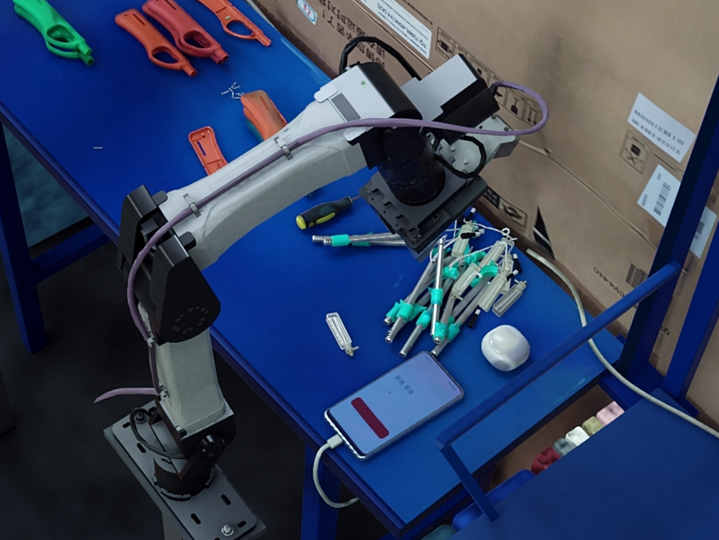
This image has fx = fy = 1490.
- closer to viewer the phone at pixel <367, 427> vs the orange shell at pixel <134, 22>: phone
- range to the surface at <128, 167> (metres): 1.96
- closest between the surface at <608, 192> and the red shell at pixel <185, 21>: surface at <608, 192>
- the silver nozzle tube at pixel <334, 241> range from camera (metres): 1.88
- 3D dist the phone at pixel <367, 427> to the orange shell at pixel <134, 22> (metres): 0.72
